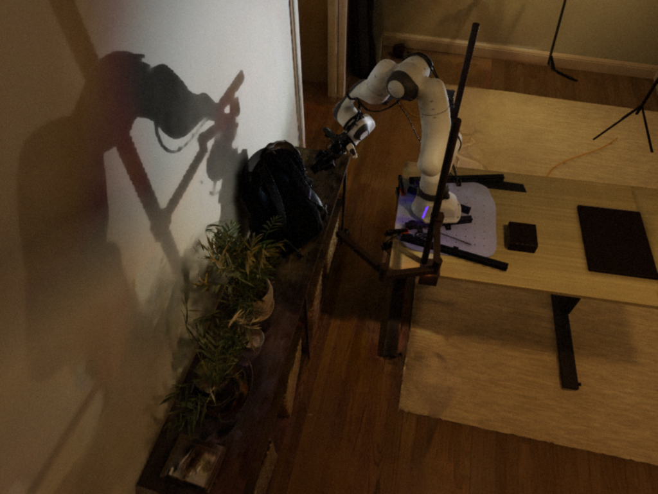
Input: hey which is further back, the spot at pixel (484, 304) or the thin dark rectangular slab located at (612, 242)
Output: The spot at pixel (484, 304).
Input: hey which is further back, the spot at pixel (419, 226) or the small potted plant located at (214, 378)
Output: The spot at pixel (419, 226).
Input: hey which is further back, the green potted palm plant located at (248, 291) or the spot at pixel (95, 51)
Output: The green potted palm plant located at (248, 291).
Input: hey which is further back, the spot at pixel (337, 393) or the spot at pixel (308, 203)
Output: The spot at pixel (337, 393).
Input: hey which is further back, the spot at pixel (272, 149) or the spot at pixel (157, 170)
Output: The spot at pixel (272, 149).
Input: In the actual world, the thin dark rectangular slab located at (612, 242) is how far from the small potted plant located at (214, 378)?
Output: 1.75 m.
